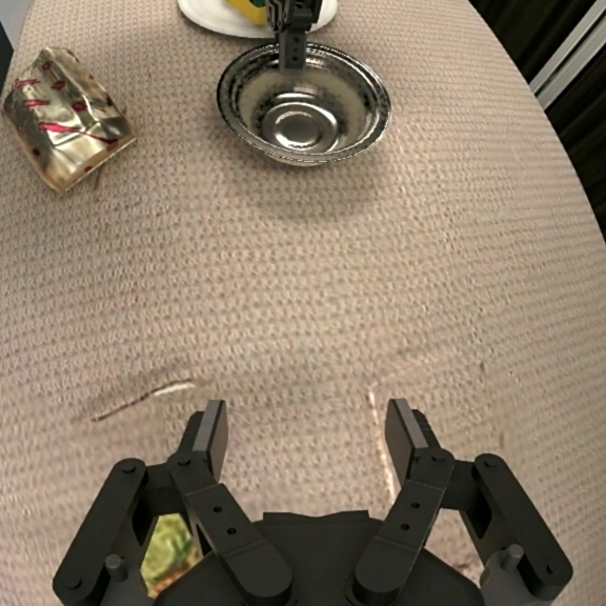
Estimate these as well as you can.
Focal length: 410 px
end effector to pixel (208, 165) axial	0.17 metres.
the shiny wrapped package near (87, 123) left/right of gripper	Left.
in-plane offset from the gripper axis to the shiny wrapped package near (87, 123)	0.16 metres left, 0.15 metres up.
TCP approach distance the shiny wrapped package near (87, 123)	0.14 metres.
